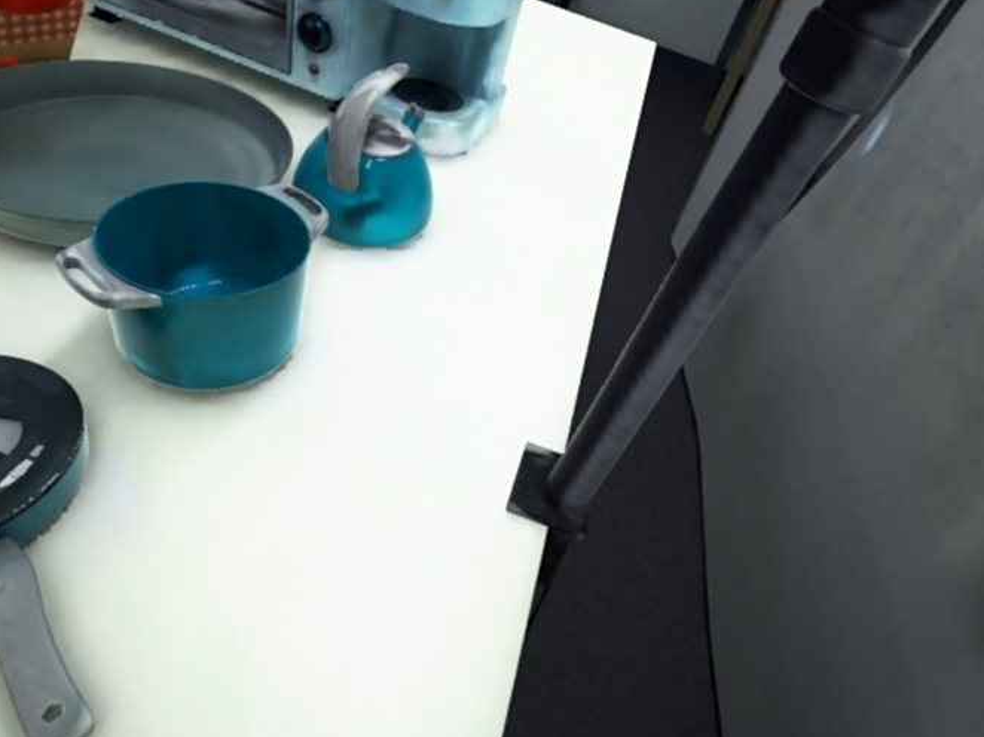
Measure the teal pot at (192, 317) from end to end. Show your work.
Physical size ≈ 13.2 cm
Endpoints: (185, 389), (194, 181)
Apparent size = √((194 - 185)² + (389 - 181)²) = 208 px
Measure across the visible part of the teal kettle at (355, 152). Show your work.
Physical size ≈ 12.1 cm
Endpoints: (344, 97), (375, 248)
Apparent size = √((375 - 344)² + (248 - 97)²) = 154 px
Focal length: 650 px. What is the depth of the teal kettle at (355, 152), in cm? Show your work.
Distance from the camera = focal length · physical size / apparent size = 650 · 12.1 / 154 = 51.1 cm
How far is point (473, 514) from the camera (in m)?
0.380
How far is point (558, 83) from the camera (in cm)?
95.8
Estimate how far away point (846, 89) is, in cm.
22.3
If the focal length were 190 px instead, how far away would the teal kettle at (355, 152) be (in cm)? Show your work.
Distance from the camera = focal length · physical size / apparent size = 190 · 12.1 / 154 = 14.9 cm
